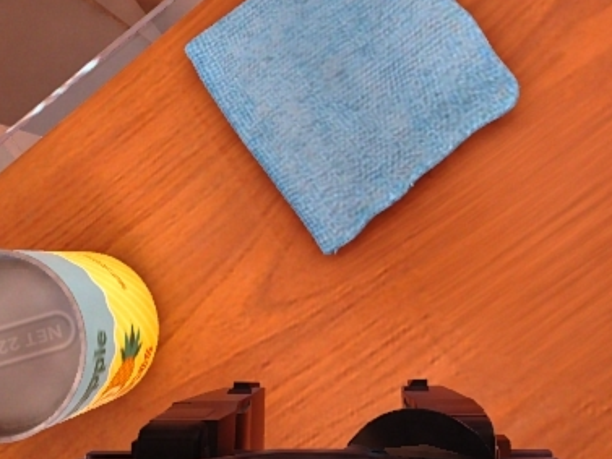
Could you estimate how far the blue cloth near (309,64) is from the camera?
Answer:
0.257 m
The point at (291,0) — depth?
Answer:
0.259 m
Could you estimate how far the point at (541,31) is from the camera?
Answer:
0.245 m
